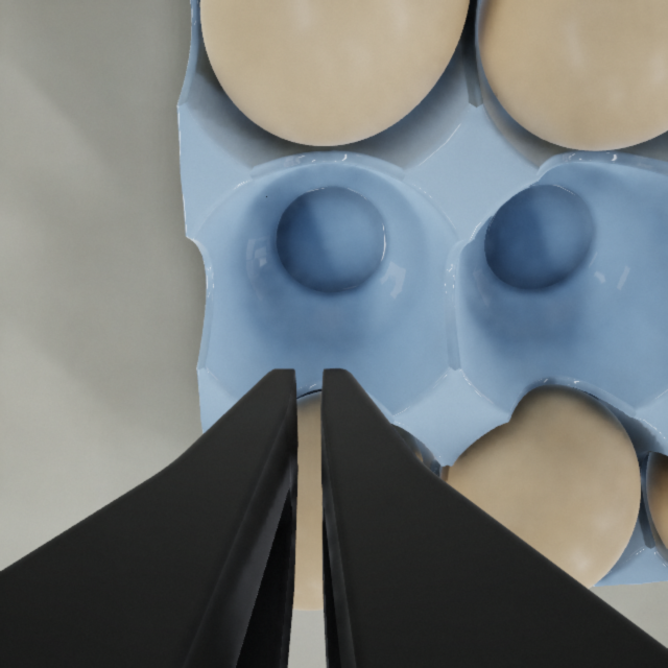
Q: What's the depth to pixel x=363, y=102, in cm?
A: 11.4 cm
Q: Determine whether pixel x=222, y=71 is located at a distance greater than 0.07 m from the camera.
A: yes
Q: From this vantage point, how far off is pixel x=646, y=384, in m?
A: 0.153 m
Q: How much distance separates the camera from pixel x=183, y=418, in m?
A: 0.187 m
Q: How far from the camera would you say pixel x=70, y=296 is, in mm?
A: 171 mm
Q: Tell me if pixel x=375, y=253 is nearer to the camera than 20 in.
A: yes
